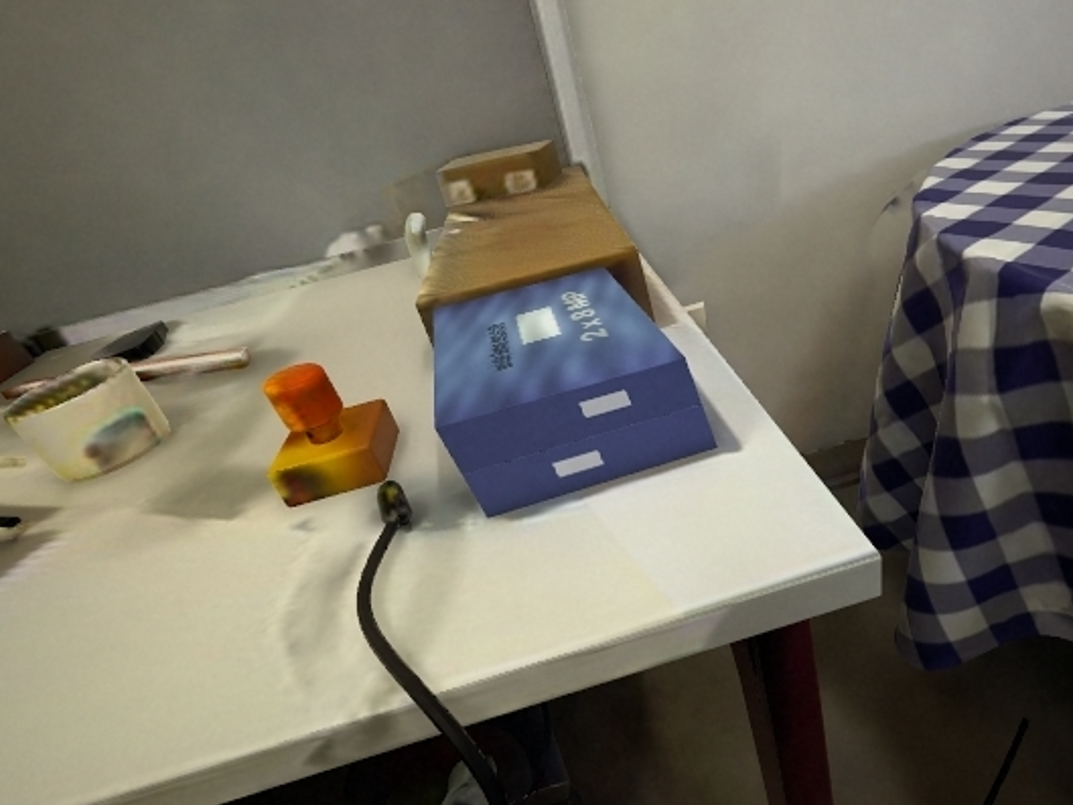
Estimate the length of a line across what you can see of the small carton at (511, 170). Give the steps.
Physical size ≈ 17.2 cm
Edges: (438, 185), (559, 161)
Size in pixels = sqrt((559 - 438)^2 + (185 - 161)^2) = 123 px
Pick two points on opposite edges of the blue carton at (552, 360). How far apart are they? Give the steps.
Physical size ≈ 14.7 cm
Edges: (434, 396), (659, 329)
Size in pixels = sqrt((659 - 434)^2 + (396 - 329)^2) = 235 px
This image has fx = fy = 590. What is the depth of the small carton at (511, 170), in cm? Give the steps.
Depth = focal length * physical size / size in pixels = 590 * 17.2 / 123 = 82.5 cm
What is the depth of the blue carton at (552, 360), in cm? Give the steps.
Depth = focal length * physical size / size in pixels = 590 * 14.7 / 235 = 36.9 cm
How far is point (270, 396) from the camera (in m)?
0.383
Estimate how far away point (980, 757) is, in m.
0.837
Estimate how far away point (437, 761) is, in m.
0.685
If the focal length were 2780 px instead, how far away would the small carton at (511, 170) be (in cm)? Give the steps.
Depth = focal length * physical size / size in pixels = 2780 * 17.2 / 123 = 388.7 cm
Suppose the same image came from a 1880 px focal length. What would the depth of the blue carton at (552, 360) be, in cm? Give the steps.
Depth = focal length * physical size / size in pixels = 1880 * 14.7 / 235 = 117.6 cm
